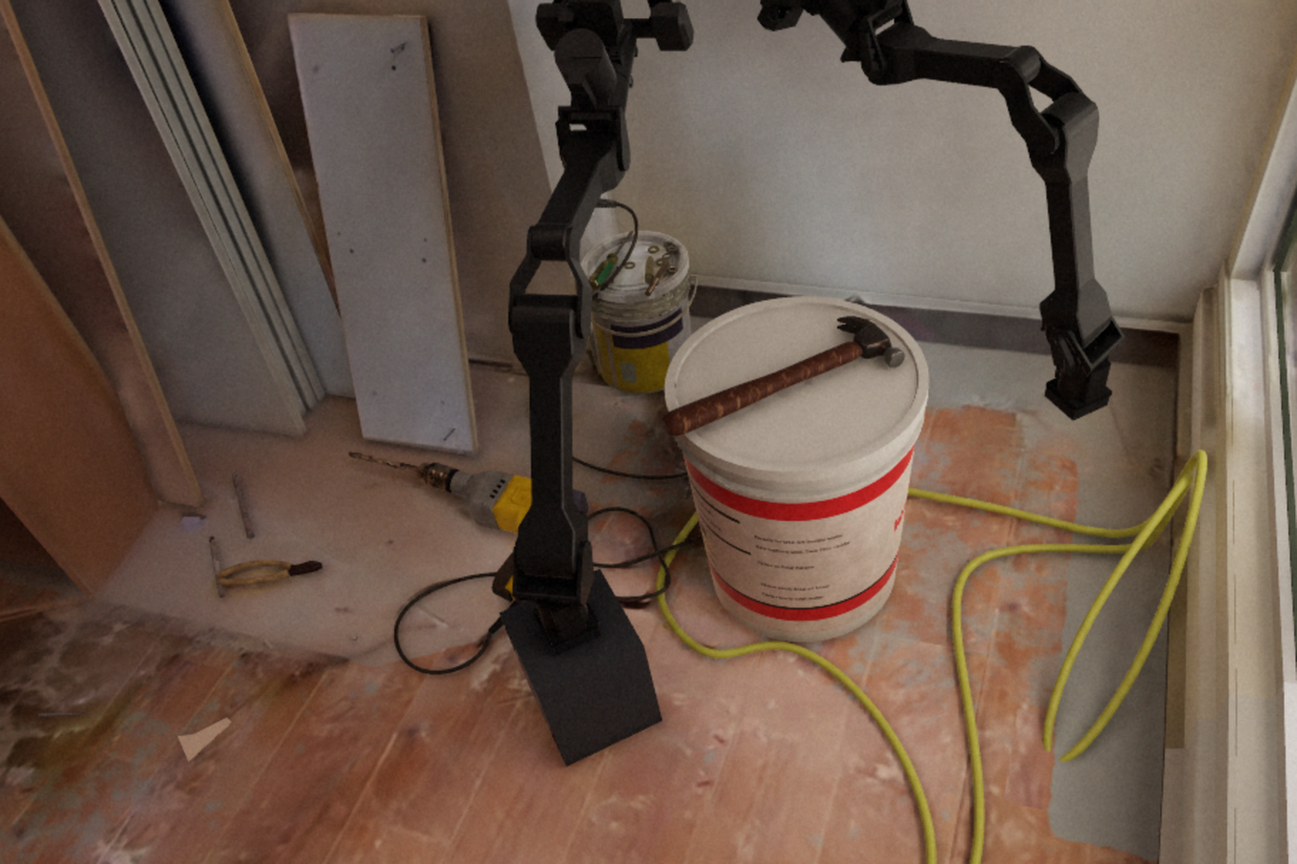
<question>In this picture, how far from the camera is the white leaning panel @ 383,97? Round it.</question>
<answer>1.5 m.</answer>
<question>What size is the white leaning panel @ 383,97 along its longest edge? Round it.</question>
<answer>0.7 m.</answer>
